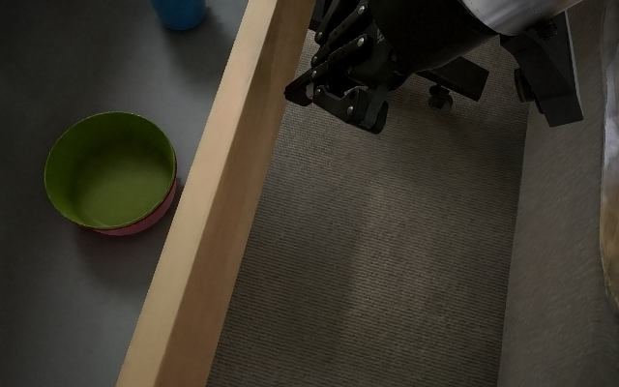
Which one is closer to the lens, the green bowl located at (113, 190) or point (591, 77), in this image? The green bowl located at (113, 190)
Distance of the pink bowl located at (168, 200) from the lens? ~519 millimeters
Give me the depth of point (296, 143). ~1176 millimeters
If you measured straight from the green bowl located at (113, 190) to the pink bowl located at (168, 200) with a ruler, what would you get? ~67 millimeters
How far away from the viewer does point (22, 158) sit? ~559 millimeters
